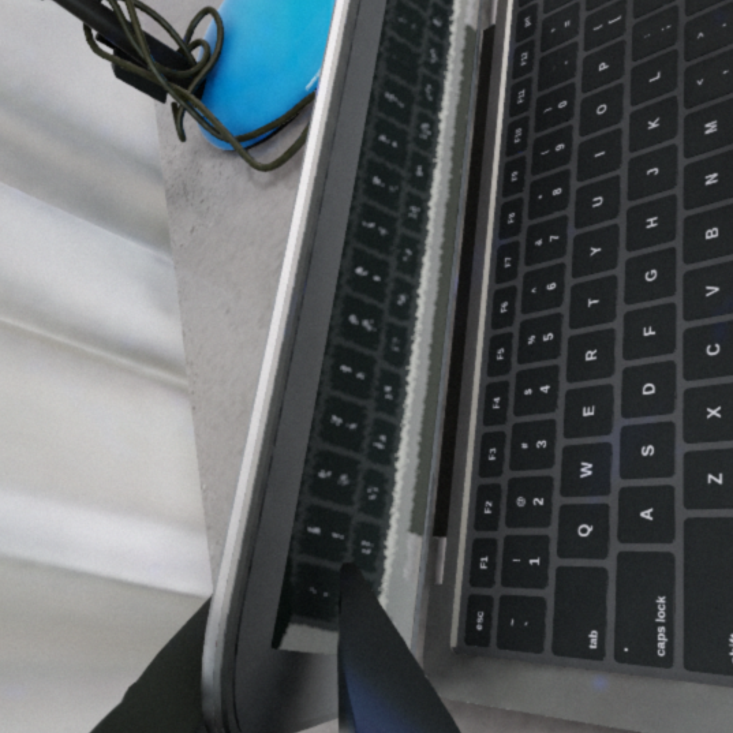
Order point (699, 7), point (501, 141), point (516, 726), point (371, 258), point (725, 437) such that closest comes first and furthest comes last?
1. point (371, 258)
2. point (725, 437)
3. point (516, 726)
4. point (699, 7)
5. point (501, 141)

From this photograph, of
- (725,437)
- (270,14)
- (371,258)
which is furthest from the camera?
(270,14)

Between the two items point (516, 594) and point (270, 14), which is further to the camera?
point (270, 14)

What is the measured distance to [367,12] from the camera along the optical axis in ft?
0.282

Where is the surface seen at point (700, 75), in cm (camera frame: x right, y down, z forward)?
(10.3, -8.9, 25.4)

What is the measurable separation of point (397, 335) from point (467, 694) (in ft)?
0.473

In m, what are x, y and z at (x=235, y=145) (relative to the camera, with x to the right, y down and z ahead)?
(-0.068, -0.115, 0.427)

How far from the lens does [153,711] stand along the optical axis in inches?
2.52

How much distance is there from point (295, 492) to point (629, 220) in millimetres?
208

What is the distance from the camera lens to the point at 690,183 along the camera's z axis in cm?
24.4

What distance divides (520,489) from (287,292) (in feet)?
0.631

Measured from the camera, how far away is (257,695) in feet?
0.227

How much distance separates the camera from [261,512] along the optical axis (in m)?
0.065

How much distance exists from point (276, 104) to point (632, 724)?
34.5 centimetres

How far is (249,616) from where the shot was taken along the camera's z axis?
0.064 m

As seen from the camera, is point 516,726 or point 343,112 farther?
point 516,726

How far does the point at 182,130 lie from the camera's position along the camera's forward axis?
1.497 ft

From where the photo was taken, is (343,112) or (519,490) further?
(519,490)

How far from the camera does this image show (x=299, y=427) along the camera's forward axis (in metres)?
0.074

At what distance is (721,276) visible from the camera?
228mm

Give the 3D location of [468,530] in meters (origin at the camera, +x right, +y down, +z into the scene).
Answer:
(0.032, 0.052, 0.258)

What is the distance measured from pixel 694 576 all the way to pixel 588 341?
0.077 meters

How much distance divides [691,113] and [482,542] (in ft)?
0.479
